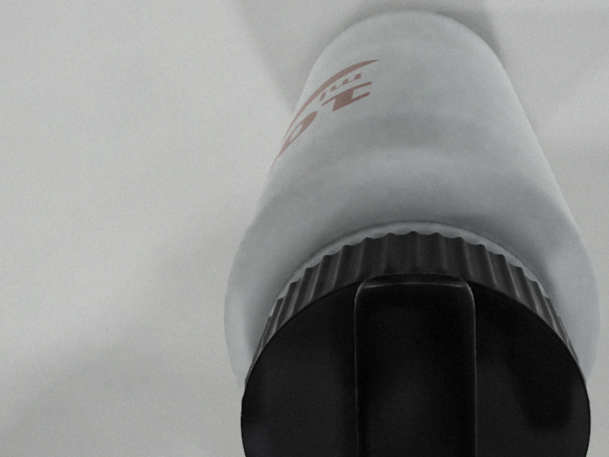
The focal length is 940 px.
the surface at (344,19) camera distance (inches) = 15.4
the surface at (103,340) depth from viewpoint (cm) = 45.8
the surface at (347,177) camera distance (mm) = 204
